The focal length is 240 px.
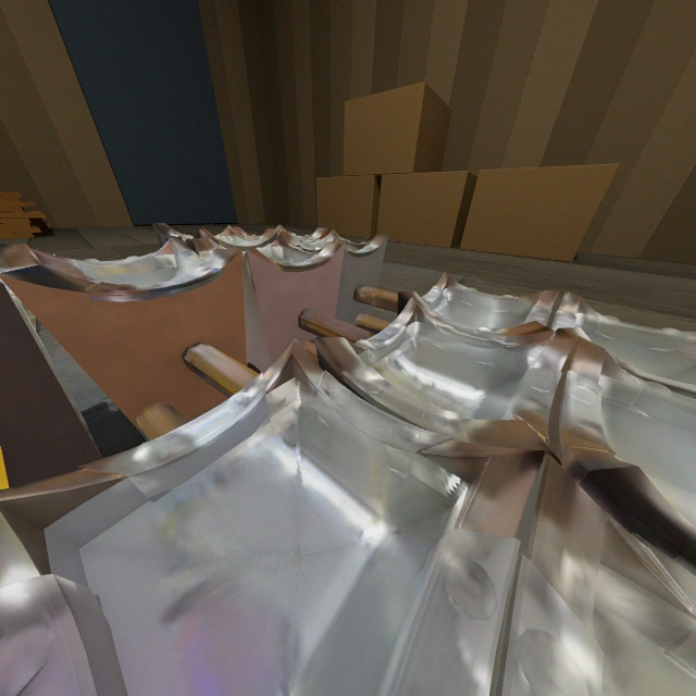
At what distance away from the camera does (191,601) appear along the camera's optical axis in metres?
0.056

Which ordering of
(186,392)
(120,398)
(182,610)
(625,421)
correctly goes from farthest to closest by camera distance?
1. (186,392)
2. (120,398)
3. (625,421)
4. (182,610)

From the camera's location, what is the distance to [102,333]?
0.373 ft

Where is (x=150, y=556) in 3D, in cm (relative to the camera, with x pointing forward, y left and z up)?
(6.1, 5.1, -5.4)

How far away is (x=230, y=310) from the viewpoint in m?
0.161

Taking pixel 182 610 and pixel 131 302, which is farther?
pixel 131 302

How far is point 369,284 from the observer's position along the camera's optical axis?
28.8cm

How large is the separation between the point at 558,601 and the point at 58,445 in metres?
0.201

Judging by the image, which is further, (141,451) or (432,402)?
(432,402)

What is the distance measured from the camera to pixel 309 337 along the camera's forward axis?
0.226m

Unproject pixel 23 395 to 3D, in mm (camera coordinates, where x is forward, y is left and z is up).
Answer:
(103, 142, -21)

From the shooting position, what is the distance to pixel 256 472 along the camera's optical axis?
83 mm

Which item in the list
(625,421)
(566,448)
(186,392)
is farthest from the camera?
(186,392)

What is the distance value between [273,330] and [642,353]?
259mm

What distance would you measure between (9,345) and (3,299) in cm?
1.9

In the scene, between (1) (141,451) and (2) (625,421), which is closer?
(1) (141,451)

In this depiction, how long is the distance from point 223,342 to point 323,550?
14.0 centimetres

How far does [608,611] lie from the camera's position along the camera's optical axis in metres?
0.050

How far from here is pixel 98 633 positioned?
0.141ft

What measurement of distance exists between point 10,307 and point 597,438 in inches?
8.52

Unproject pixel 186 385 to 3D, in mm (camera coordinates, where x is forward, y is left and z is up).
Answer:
(159, 109, -25)

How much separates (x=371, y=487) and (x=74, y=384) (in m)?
0.295

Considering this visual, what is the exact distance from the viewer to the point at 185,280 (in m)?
0.134
